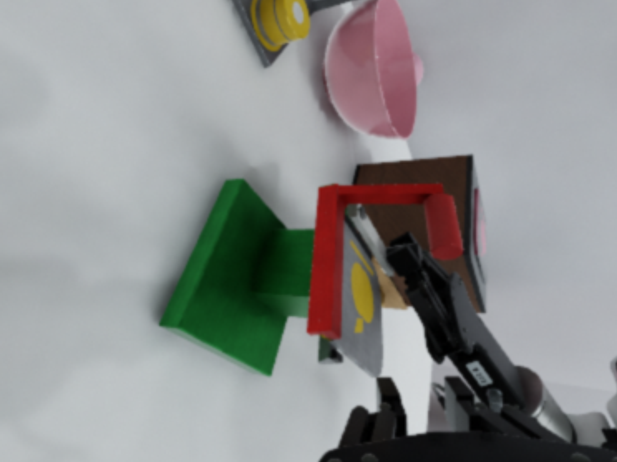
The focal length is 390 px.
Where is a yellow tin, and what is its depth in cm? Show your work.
Position in the image: (281, 9)
Edge pixels: (257, 25), (306, 9)
Size in the image = √((306 − 257)² + (25 − 9)²) = 52 px
True size ≈ 4.2 cm
Depth = focal length × true size / size in the image = 390 × 4.2 / 52 = 31.5 cm
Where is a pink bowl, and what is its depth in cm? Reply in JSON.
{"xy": [372, 80], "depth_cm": 34.6}
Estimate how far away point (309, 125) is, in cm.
38.2
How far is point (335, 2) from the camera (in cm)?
37.3
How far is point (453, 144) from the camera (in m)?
0.68
